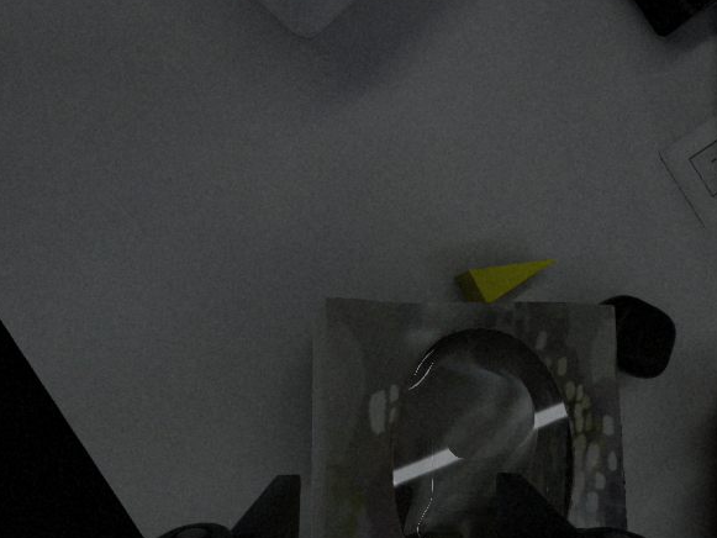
(1) I need the depth offset of pixel <632, 326> relative to pixel <517, 505>, please.
A) 0.7in
B) 3.1in
C) 1.5in
D) 6.3in
Solution: D
(2) distance from camera to pixel <72, 364>?
A) 9.8in
B) 5.7in
Solution: A
(3) Find the depth of the yellow block seen at <481, 283>.
A) 14.4in
B) 10.1in
C) 7.1in
D) 4.9in
Solution: B
(4) What is the distance between the camera and pixel <604, 186>?
A) 6.0in
B) 2.9in
C) 12.4in
D) 1.4in
Solution: C
(5) Estimate the distance between the camera and pixel <449, 119>.
A) 18.5in
B) 12.1in
C) 28.3in
Solution: B
